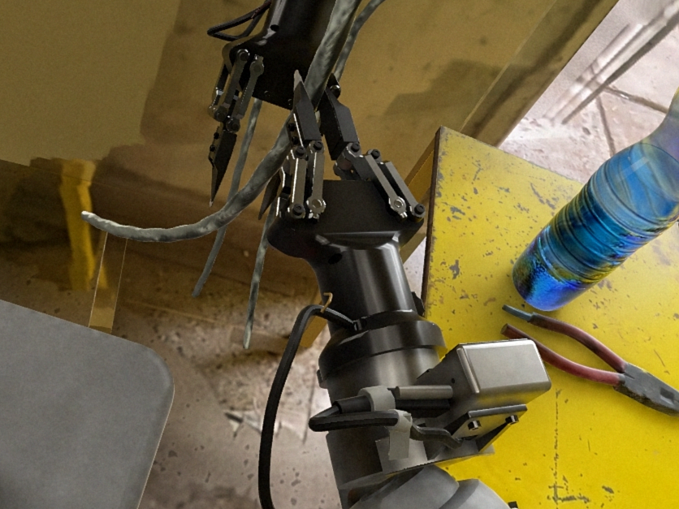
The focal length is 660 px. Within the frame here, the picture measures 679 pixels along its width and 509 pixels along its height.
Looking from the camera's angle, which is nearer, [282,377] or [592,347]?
[282,377]

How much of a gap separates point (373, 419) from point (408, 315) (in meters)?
0.116

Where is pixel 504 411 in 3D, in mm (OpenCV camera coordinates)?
(68, 65, 274)

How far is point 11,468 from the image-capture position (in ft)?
2.211

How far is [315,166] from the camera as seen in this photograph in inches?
14.59

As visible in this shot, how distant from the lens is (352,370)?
1.069 ft

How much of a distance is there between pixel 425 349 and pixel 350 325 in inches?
1.58

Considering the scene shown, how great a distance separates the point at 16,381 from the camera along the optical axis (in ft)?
2.375

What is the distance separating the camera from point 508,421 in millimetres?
279

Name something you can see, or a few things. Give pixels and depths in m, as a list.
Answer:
- long grey rod [278, 157]: 0.462 m
- pliers [676, 402]: 0.656 m
- blue water bottle [650, 165]: 0.535 m

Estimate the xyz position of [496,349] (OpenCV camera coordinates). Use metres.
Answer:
(0.064, 0.039, 0.270)

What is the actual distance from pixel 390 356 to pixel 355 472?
5.7cm

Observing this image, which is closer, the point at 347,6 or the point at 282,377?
the point at 282,377

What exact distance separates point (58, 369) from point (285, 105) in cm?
45.0

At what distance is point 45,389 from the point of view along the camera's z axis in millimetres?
731

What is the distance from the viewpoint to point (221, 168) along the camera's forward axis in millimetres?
500

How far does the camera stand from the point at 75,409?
0.731 metres

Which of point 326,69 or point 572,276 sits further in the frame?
point 572,276
